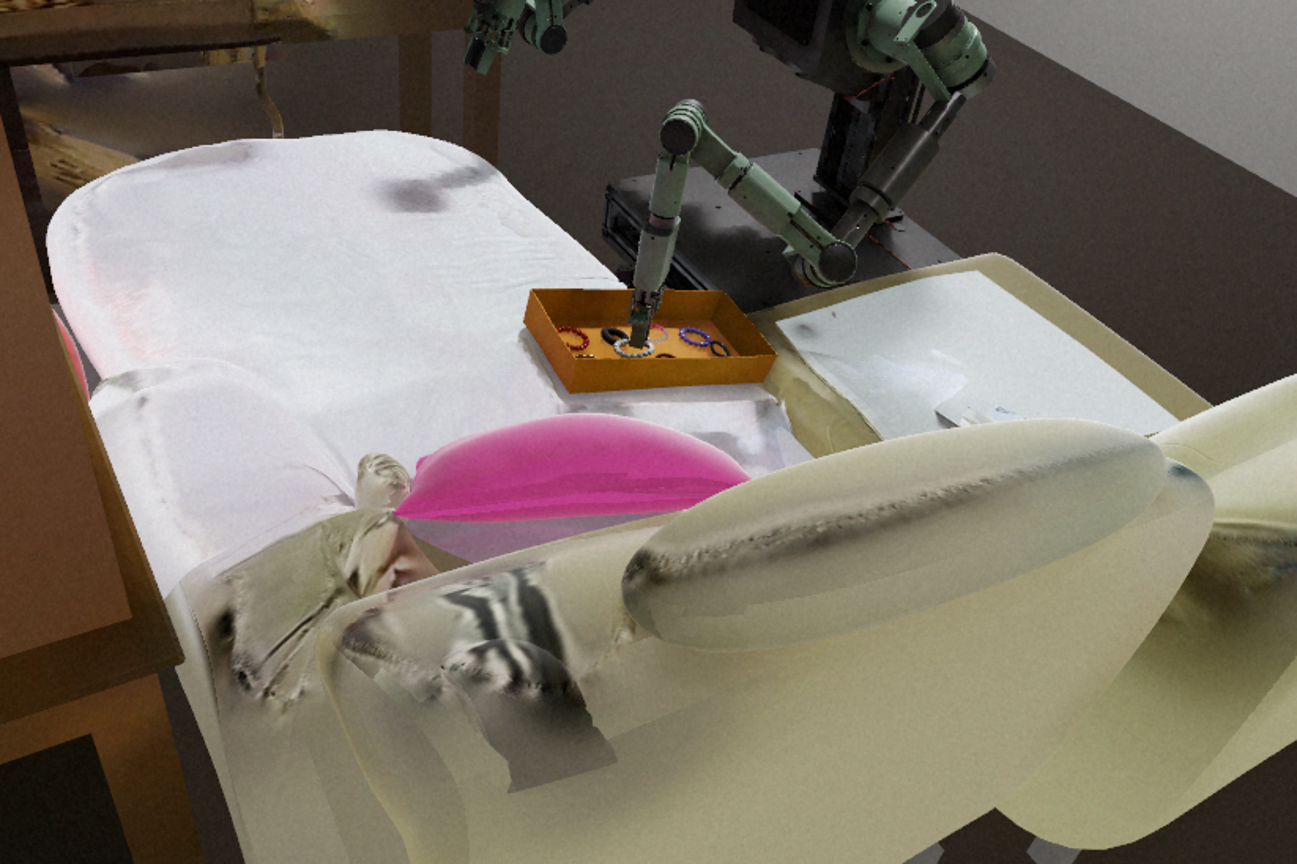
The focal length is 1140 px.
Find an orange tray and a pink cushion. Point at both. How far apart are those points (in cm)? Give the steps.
Orange tray: at (746, 352), depth: about 194.7 cm
Pink cushion: at (639, 478), depth: about 124.8 cm
Offset across the image: about 25.0 cm
Depth offset = 194.7 - 124.8 = 69.9 cm
Straight-line distance = sqrt(offset across the image^2 + depth offset^2) = sqrt(25.0^2 + 69.9^2) = 74.2 cm
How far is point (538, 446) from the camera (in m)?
1.276
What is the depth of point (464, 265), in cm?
199.1
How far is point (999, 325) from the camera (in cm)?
208.7
